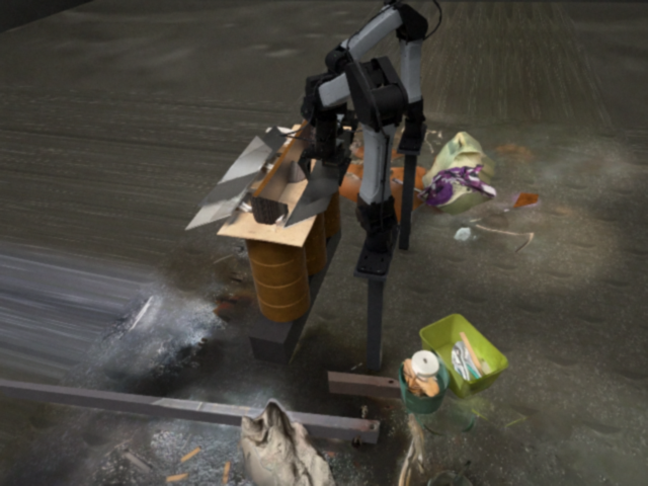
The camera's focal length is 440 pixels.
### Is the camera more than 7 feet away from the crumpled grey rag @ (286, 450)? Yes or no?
No

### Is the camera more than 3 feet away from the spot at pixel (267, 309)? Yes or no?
Yes

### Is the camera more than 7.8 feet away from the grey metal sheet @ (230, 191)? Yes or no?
No

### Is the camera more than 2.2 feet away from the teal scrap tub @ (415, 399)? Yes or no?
Yes

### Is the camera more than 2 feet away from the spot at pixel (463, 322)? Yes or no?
Yes

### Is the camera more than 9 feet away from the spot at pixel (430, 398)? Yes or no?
No

